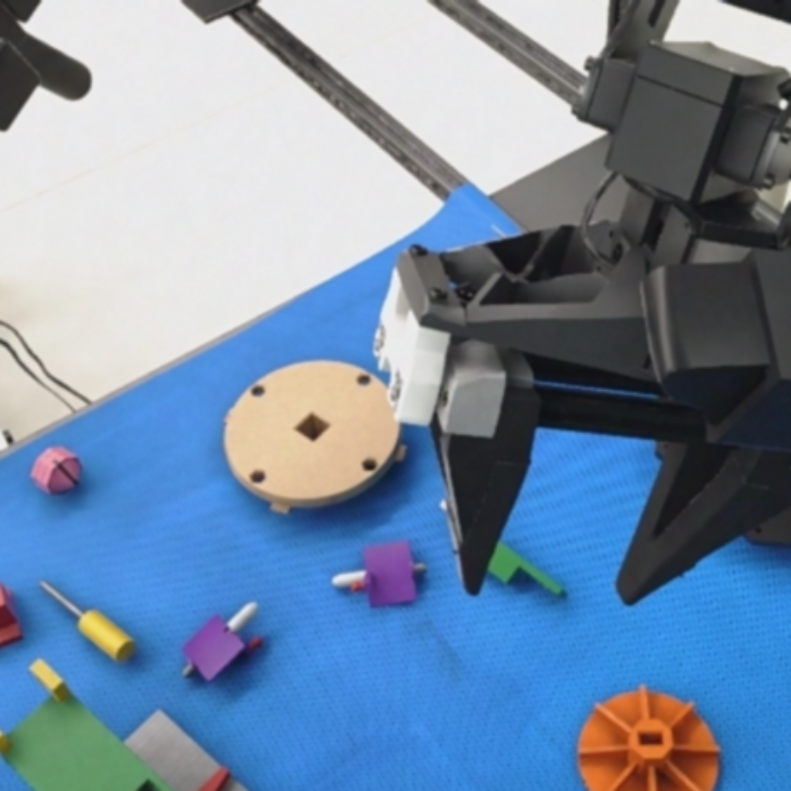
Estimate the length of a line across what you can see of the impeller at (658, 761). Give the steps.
True span ≈ 7.5 cm
Edges: (580, 735), (714, 780)
Span in pixels = √((714 − 580)² + (780 − 735)²) = 141 px
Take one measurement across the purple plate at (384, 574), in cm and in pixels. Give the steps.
True span ≈ 5.8 cm
Edges: (332, 582), (427, 568)
Span in pixels = √((427 − 332)² + (582 − 568)²) = 96 px
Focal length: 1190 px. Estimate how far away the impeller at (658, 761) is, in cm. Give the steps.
Depth = focal length × true span ÷ span in pixels = 1190 × 7.5 ÷ 141 = 63.3 cm
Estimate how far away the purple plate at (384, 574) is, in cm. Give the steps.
Depth = focal length × true span ÷ span in pixels = 1190 × 5.8 ÷ 96 = 71.9 cm
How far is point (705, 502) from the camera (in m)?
0.378
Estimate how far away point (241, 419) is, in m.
0.777
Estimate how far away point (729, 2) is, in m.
0.316
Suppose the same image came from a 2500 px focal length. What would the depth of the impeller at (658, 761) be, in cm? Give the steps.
Depth = focal length × true span ÷ span in pixels = 2500 × 7.5 ÷ 141 = 133.0 cm
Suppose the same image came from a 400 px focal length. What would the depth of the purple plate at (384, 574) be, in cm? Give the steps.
Depth = focal length × true span ÷ span in pixels = 400 × 5.8 ÷ 96 = 24.2 cm
